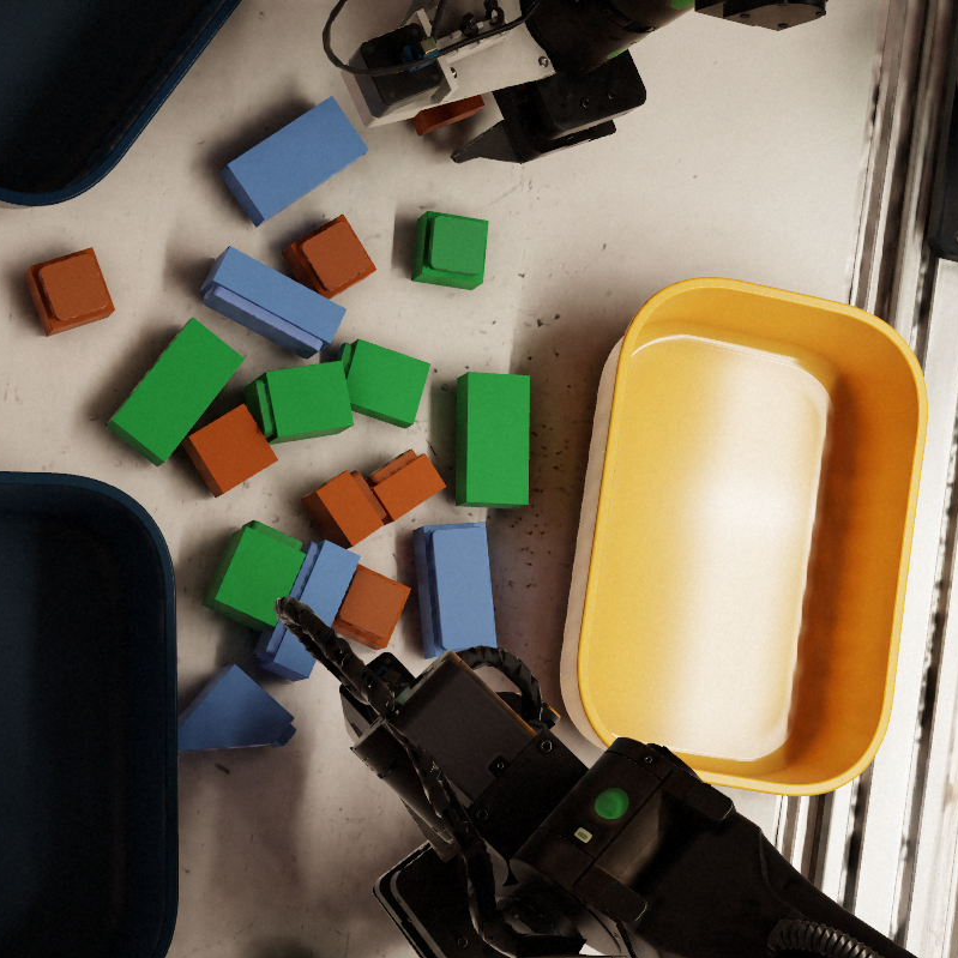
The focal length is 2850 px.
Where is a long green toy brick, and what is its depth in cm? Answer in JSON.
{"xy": [494, 468], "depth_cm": 138.5}
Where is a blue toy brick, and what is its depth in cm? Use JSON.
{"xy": [329, 143], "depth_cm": 137.4}
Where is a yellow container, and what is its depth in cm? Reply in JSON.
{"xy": [800, 410], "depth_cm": 145.7}
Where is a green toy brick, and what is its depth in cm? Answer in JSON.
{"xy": [260, 568], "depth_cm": 134.0}
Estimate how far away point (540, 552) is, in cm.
141.4
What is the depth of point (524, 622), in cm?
140.9
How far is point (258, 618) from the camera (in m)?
1.338
